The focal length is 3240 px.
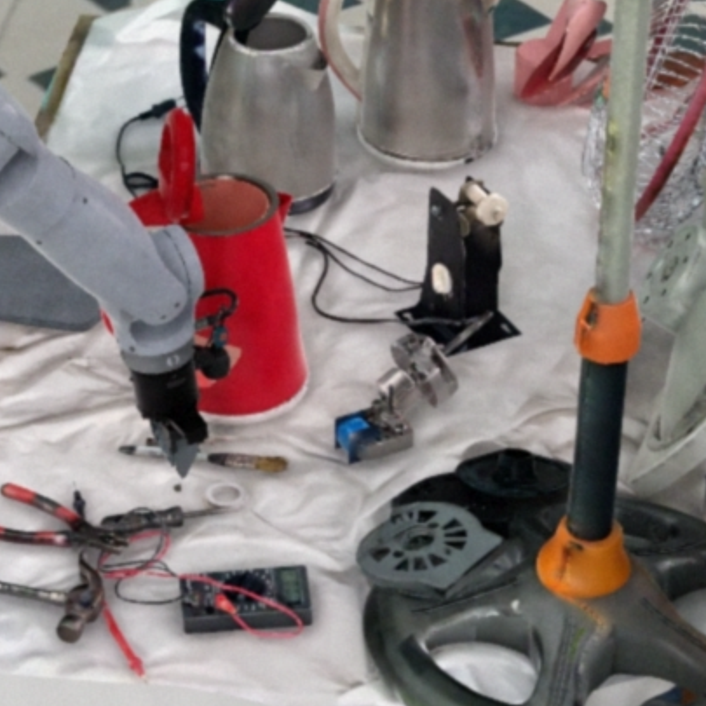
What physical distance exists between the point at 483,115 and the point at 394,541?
2.762 feet

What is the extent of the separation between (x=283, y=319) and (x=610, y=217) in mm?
629

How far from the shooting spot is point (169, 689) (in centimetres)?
315.3

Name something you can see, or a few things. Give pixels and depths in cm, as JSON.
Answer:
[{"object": "fan stand", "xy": [548, 616], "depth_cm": 315.1}, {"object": "silver motor assembly", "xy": [427, 377], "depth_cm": 348.3}, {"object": "steel kettle", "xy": [438, 96], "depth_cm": 391.5}, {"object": "light grey plastic housing", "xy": [675, 454], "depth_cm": 333.2}, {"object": "grey fan blade", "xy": [689, 264], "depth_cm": 342.7}, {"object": "black motor cover", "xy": [534, 473], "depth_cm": 338.4}]

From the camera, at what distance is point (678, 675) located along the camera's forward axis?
3159 mm

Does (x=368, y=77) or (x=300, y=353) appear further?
(x=368, y=77)

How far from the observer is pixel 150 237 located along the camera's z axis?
10.351 feet

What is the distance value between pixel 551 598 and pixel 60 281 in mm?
827

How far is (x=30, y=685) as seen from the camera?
316.3 cm

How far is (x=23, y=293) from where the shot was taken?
3.686 metres

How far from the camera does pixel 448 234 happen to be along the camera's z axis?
3.600 metres

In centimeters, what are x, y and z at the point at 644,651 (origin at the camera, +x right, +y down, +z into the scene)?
(28.4, 29.1, 315.8)

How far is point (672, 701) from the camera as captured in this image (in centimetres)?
416.0

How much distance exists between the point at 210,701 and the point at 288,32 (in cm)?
102.1

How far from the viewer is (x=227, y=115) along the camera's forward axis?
12.495 feet

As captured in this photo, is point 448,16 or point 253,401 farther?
point 448,16

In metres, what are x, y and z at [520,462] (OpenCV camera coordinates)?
(0.174, 0.114, 3.369)
